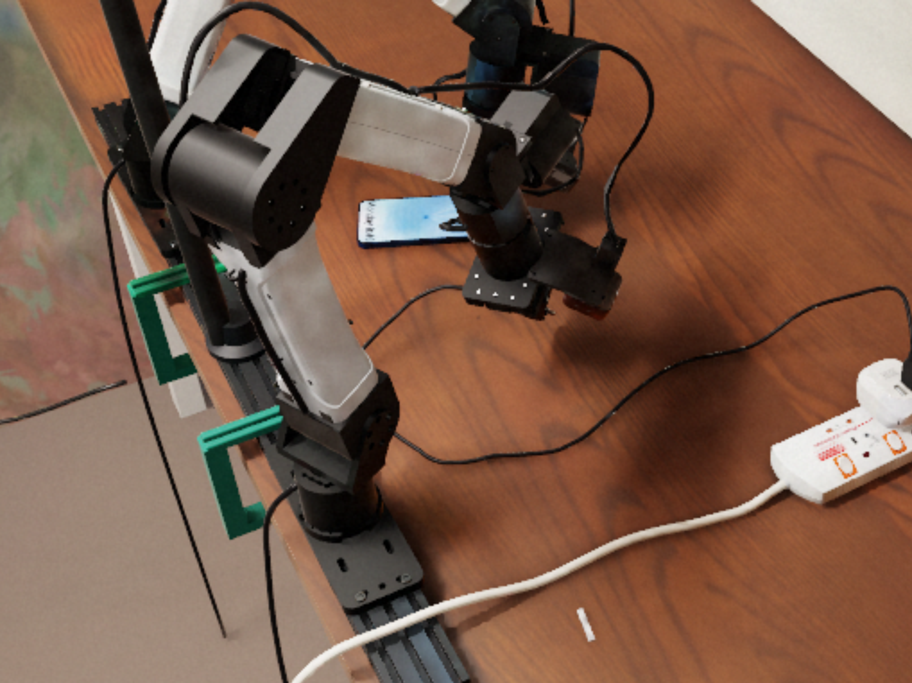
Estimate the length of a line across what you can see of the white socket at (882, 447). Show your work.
Real span ≈ 6.3 cm
Edge pixels: (865, 409), (893, 469)
Span in pixels = sqrt((893 - 865)^2 + (469 - 409)^2) = 66 px
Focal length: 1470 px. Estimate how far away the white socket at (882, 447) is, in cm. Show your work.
Distance from the camera = focal length * real span / span in pixels = 1470 * 6.3 / 66 = 140.3 cm
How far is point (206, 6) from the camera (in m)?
1.360
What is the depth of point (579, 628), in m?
1.190
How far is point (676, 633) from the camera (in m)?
1.186
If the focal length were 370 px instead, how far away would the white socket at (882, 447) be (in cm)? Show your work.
Distance from the camera = focal length * real span / span in pixels = 370 * 6.3 / 66 = 35.3 cm
